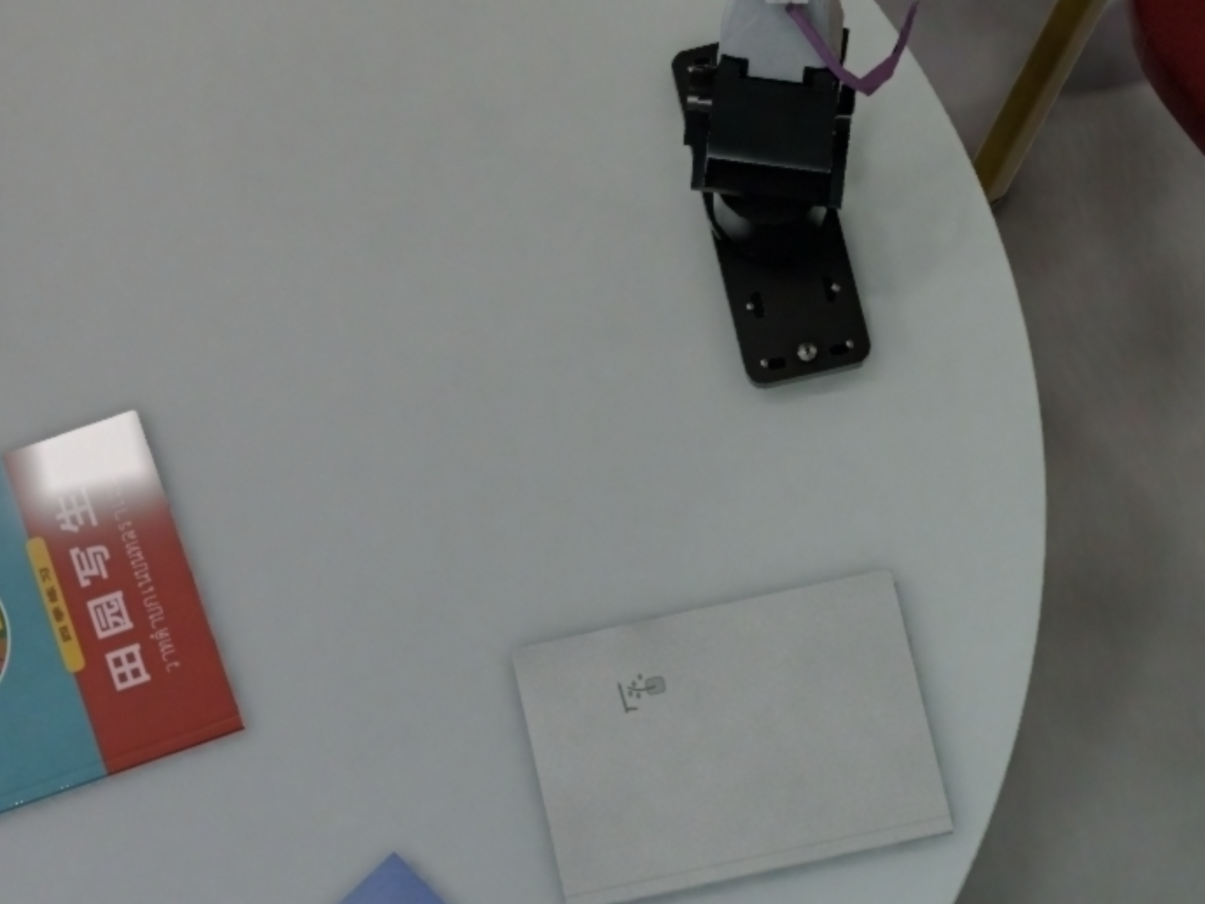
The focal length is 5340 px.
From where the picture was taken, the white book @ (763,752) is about 287 centimetres away.
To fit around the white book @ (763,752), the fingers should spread 15 centimetres.
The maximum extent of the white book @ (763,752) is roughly 21 centimetres.
